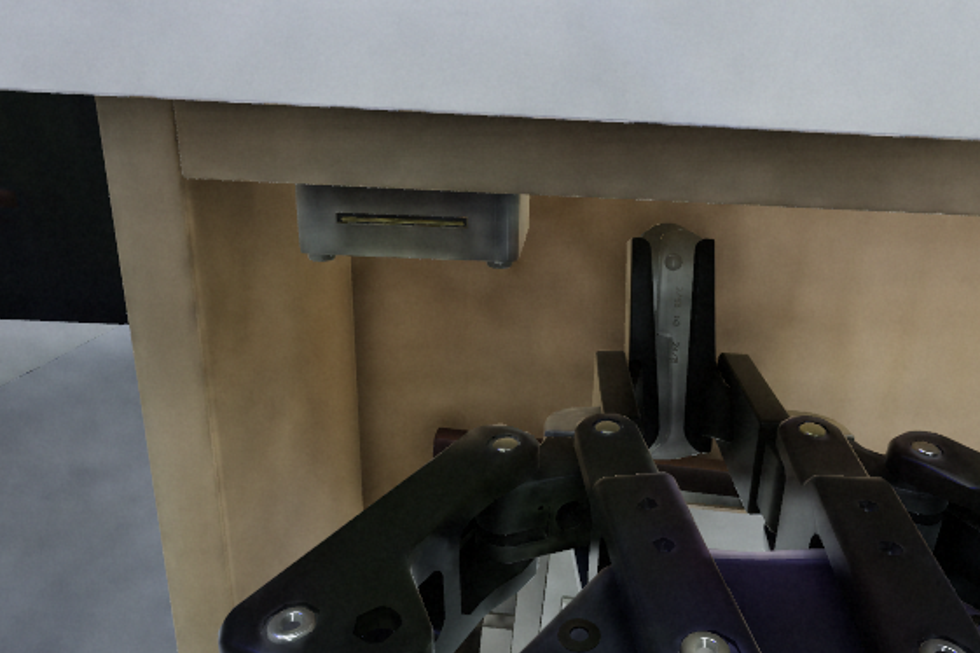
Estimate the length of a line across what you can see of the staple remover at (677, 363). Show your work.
Real size: about 5.6 cm
Endpoints: (660, 223), (689, 455)
Size in pixels = sqrt((689 - 660)^2 + (455 - 223)^2) = 234 px
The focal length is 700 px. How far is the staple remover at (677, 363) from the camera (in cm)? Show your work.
Distance = focal length * real size / size in pixels = 700 * 5.6 / 234 = 16.8 cm
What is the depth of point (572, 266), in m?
0.201
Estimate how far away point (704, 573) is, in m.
0.084
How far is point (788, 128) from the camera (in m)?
0.089
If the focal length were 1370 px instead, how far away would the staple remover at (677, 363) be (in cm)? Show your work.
Distance = focal length * real size / size in pixels = 1370 * 5.6 / 234 = 32.8 cm
